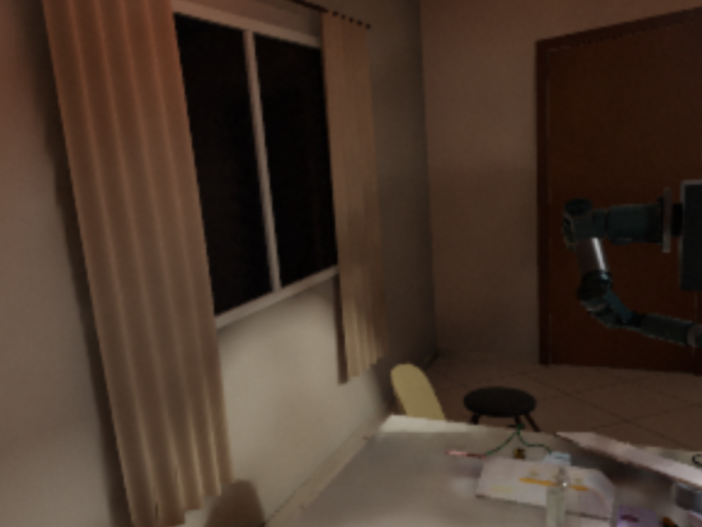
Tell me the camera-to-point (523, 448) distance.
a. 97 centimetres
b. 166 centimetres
b
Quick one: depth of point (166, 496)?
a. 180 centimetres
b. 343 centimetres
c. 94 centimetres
a
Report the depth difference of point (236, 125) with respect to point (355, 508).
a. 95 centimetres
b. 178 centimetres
a
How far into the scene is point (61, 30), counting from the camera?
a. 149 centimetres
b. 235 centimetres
a
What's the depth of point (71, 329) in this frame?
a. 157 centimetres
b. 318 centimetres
a
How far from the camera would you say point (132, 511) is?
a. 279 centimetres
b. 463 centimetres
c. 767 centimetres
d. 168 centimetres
d
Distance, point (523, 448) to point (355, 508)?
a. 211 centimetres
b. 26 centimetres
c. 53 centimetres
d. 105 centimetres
c
